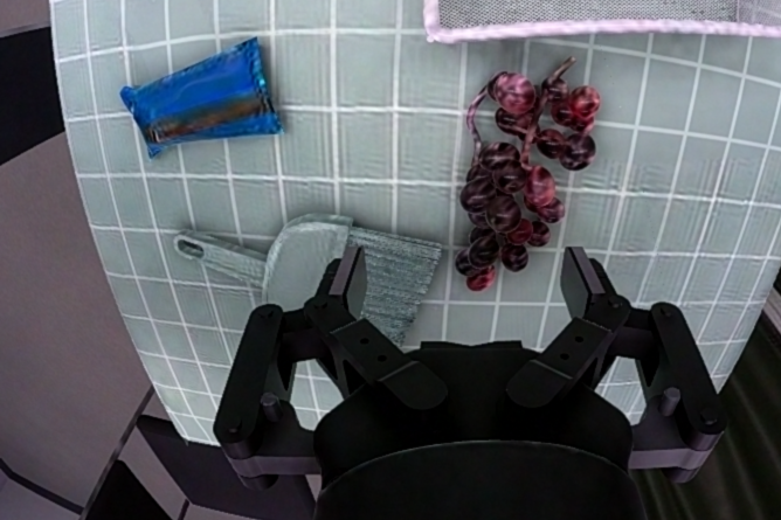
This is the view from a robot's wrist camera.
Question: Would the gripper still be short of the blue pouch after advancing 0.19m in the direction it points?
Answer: no

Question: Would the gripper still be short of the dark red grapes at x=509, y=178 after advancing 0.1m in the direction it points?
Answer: no

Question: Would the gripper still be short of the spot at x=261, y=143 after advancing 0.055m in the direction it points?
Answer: yes

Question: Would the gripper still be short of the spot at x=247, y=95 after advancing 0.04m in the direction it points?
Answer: yes

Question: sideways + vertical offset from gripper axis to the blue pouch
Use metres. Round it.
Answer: 0.15m to the left; 0.06m up

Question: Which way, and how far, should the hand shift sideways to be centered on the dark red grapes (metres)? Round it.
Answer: 0.03m to the right

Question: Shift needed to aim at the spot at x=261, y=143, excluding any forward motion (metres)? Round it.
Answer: 0.13m to the left; 0.03m up

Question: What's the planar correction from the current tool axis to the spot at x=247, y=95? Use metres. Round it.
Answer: 0.13m to the left; 0.06m up

